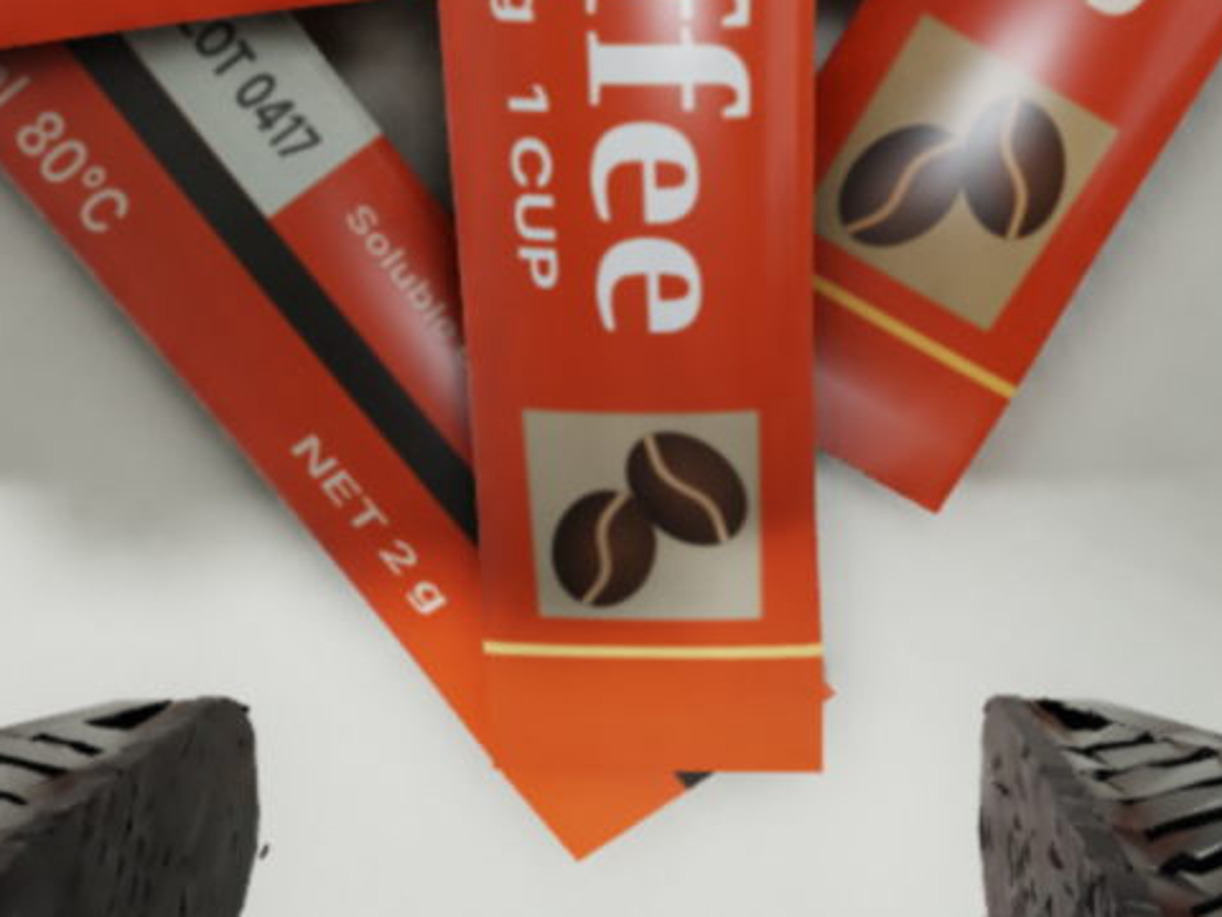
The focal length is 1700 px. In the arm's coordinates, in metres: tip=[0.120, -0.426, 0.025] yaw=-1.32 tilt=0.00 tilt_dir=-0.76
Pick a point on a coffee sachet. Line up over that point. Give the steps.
Coffee sachet: at (678, 105)
Spot straight below the gripper: (653, 552)
Error right in the picture ≈ 0.003 m
Error up in the picture ≈ 0.032 m
Picture right, in the arm's axes = (cos(yaw), sin(yaw)) = (cos(-1.32), sin(-1.32)) = (0.248, -0.969)
Picture up, in the arm's axes = (-sin(yaw), cos(yaw)) = (0.969, 0.248)
Move = error right × picture right + error up × picture up = 0.003 × (0.248, -0.969) + 0.032 × (0.969, 0.248) = (0.032, 0.005) m
Goal = tip + move = (0.120, -0.426) + (0.032, 0.005) = (0.152, -0.421) m
Length of the move = √(0.032² + 0.005²) = 0.032 m
Lined up before moving (within 0.02 m)? 0.032 ≥ 0.02, so no
